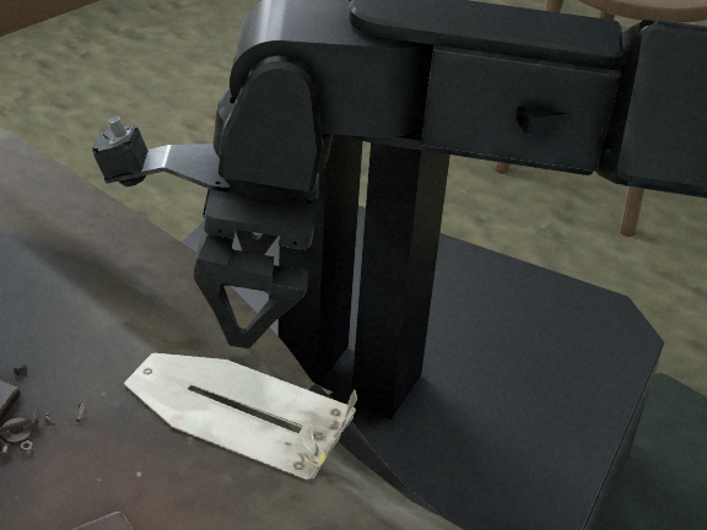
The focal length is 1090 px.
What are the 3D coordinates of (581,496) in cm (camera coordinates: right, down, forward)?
(23.3, 23.7, 112.9)

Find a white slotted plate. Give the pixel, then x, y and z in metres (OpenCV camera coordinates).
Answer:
(323, 421), at (-0.022, 0.115, 0.803)

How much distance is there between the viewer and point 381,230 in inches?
41.49

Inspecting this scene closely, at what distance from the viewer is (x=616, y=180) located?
0.58 metres

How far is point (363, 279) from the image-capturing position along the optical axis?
1.10m

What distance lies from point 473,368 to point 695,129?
0.73 metres

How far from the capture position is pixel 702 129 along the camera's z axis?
0.56 meters

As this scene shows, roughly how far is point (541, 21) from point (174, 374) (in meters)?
0.40

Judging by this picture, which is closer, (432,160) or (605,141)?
(605,141)

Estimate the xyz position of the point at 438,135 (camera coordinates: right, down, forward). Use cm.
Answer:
(4.8, -7.3, 62.0)

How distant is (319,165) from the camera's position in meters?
0.65

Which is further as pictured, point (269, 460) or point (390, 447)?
point (390, 447)

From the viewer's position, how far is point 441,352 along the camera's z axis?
4.217ft

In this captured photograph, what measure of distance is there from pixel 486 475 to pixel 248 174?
0.61m

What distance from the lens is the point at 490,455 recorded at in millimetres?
1165

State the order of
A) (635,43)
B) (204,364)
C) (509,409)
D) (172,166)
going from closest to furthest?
1. (635,43)
2. (172,166)
3. (204,364)
4. (509,409)

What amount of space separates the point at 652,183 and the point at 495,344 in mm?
749

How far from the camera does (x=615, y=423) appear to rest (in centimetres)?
121.1
